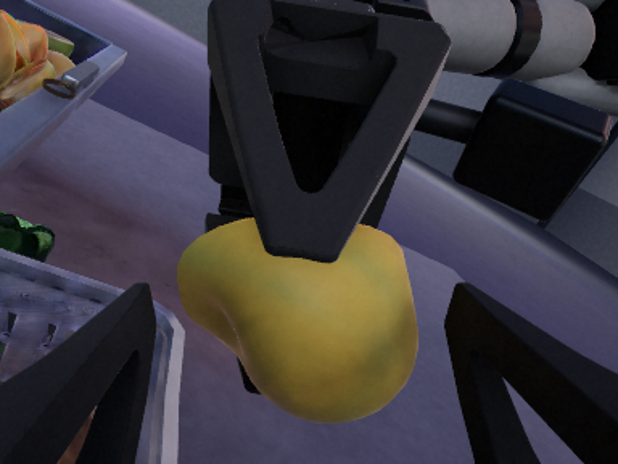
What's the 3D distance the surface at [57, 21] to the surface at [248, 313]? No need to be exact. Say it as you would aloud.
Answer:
Twenty-four inches
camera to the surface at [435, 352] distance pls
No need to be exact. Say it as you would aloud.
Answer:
Sixty inches
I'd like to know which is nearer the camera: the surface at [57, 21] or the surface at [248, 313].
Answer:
The surface at [248, 313]
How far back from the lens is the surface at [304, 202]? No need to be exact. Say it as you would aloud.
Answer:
Four inches
